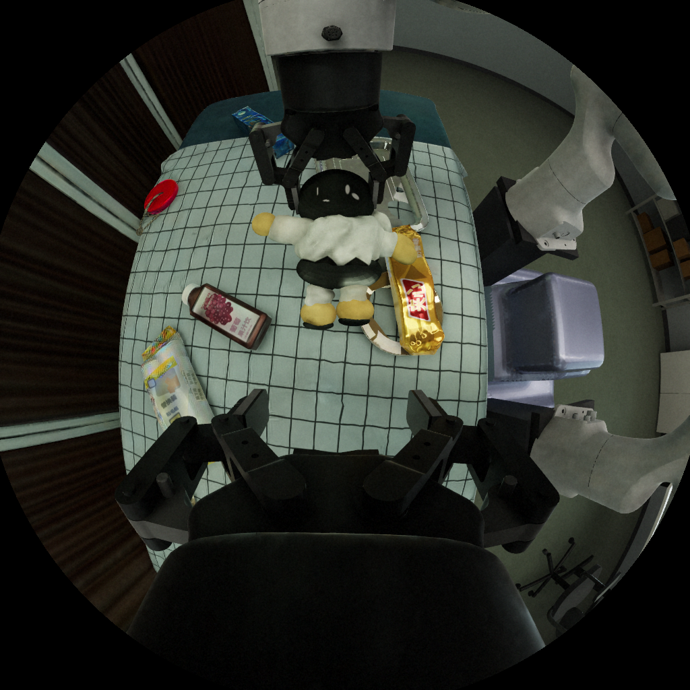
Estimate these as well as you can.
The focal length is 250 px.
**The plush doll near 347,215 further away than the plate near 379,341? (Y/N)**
N

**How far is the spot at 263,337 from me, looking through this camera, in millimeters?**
Estimated at 368 mm.

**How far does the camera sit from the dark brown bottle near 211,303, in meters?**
Maybe 0.332 m.

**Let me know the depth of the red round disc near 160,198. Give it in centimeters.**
That's 37.3 cm.

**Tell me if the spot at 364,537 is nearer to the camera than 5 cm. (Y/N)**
Y

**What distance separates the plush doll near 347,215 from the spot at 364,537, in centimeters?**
roughly 23.7 cm

